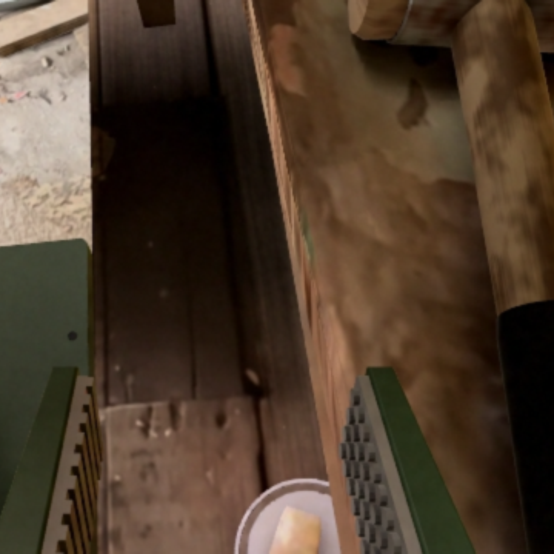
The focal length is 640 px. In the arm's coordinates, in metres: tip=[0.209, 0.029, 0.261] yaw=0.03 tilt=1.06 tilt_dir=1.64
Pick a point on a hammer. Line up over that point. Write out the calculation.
Hammer: at (497, 53)
Where the gripper would land: (237, 512)
Error right in the image ≈ 0.107 m
Error up in the image ≈ 0.154 m
Image right, in the arm's axes = (cos(yaw), sin(yaw)) = (cos(0.03), sin(0.03)) = (1.000, 0.030)
Image up, in the arm's axes = (-sin(yaw), cos(yaw)) = (-0.030, 1.000)
Move = error right * image right + error up * image up = 0.107 * (1.000, 0.030) + 0.154 * (-0.030, 1.000) = (0.102, 0.157) m
Goal = tip + move = (0.209, 0.029) + (0.102, 0.157) = (0.311, 0.186) m
Distance to move = sqrt(0.102^2 + 0.157^2) = 0.187 m
Lined up before the move (within 0.02 m)? 0.187 >= 0.02, so no
